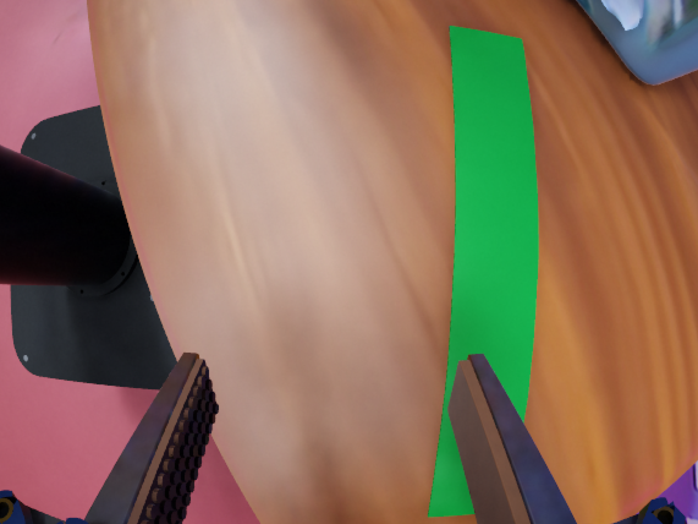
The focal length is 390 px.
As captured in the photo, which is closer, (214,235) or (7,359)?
(214,235)

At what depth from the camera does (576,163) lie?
0.21 meters

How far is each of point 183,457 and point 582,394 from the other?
0.22 m

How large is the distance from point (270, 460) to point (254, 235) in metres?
0.12

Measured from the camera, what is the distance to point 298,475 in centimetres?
19.3

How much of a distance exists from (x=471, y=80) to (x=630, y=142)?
0.12 meters

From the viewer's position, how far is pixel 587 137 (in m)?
0.21

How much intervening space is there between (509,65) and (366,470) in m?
0.25

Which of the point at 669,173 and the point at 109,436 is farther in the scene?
the point at 109,436

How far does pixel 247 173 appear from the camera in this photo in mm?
202

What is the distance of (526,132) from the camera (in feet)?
0.67

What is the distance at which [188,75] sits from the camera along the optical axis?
0.674 feet

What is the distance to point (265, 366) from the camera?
19.6 centimetres

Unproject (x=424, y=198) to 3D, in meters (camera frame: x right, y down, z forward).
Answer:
(0.040, -0.033, 0.203)

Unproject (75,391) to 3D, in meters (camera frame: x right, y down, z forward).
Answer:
(-0.786, 0.377, 0.891)

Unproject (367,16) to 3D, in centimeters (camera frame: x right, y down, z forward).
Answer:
(1.2, -15.2, 21.0)

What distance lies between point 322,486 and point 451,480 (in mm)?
72

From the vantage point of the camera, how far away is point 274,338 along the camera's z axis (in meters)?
0.20

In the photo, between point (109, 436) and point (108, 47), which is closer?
point (108, 47)

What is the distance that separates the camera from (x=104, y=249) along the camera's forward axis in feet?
1.54

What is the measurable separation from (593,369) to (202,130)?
27.1 centimetres
